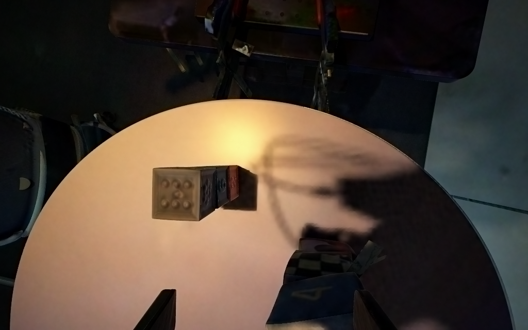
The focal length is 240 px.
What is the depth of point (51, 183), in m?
0.965
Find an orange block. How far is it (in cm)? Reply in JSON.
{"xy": [232, 194], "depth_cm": 37.8}
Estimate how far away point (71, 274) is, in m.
0.452
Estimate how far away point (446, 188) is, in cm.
115.4
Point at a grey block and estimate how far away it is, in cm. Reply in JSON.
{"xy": [168, 193], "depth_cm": 25.5}
